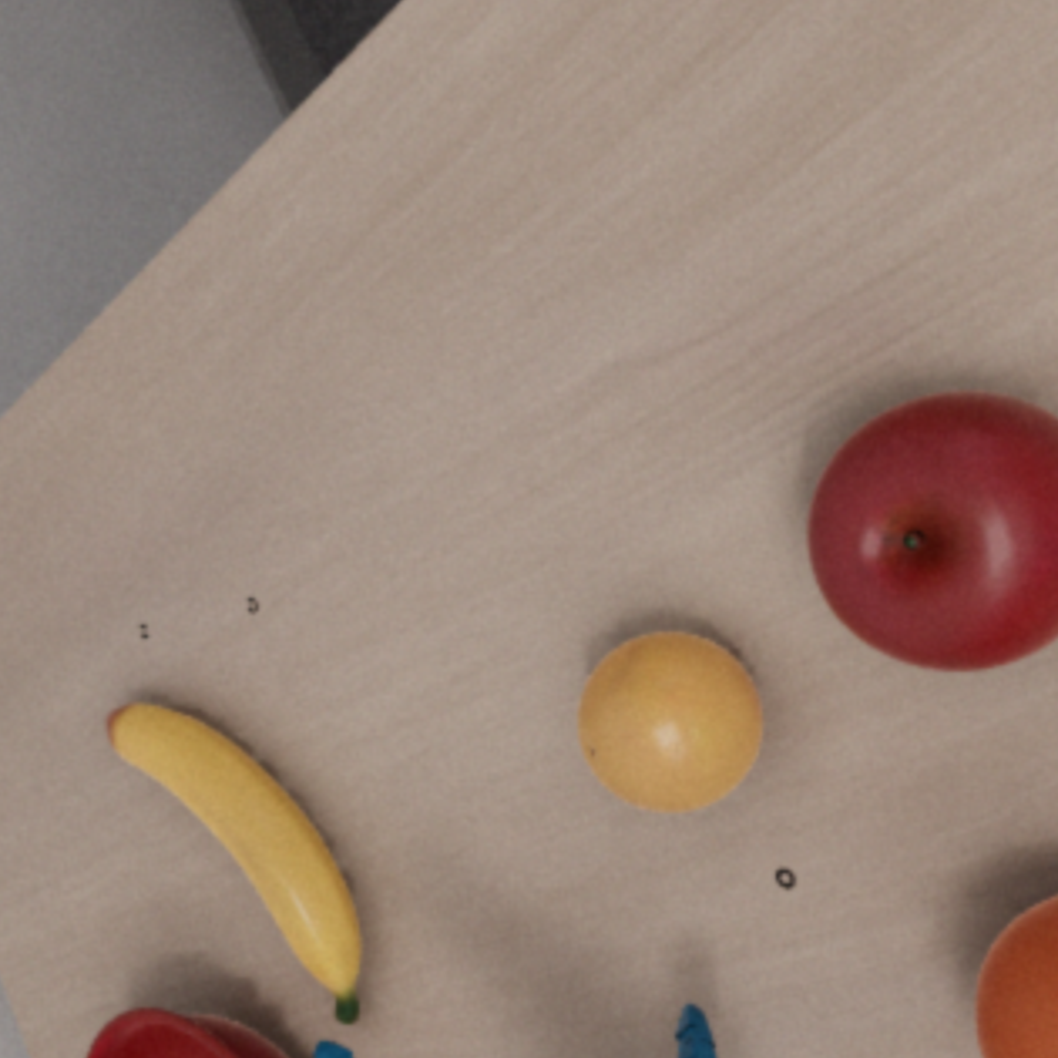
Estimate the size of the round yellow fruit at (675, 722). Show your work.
True size ≈ 5.8 cm
Opposite edges: (577, 722), (762, 722)
Apparent size = 762 - 577 = 185 px
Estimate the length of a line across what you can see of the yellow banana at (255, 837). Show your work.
True size ≈ 15.5 cm
Opposite edges: (146, 705), (359, 963)
Apparent size = sqrt((359 - 146)^2 + (963 - 705)^2) = 335 px
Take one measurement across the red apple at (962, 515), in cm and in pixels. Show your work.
True size ≈ 7.3 cm
Opposite edges: (962, 389), (962, 670)
Apparent size = 670 - 389 = 281 px
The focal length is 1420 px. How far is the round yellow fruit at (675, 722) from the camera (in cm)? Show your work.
Depth = focal length * true size / apparent size = 1420 * 5.8 / 185 = 44.5 cm
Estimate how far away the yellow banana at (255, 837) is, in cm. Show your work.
Depth = focal length * true size / apparent size = 1420 * 15.5 / 335 = 65.7 cm
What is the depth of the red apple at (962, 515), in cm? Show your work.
Depth = focal length * true size / apparent size = 1420 * 7.3 / 281 = 36.9 cm
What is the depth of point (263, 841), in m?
0.612
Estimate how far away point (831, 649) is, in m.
0.459
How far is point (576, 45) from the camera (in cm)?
48.9
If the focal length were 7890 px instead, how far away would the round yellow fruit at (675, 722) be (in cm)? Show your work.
Depth = focal length * true size / apparent size = 7890 * 5.8 / 185 = 247.4 cm
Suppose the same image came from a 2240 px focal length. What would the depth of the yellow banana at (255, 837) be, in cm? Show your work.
Depth = focal length * true size / apparent size = 2240 * 15.5 / 335 = 103.6 cm
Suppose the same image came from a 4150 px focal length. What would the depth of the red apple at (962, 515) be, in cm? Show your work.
Depth = focal length * true size / apparent size = 4150 * 7.3 / 281 = 107.8 cm
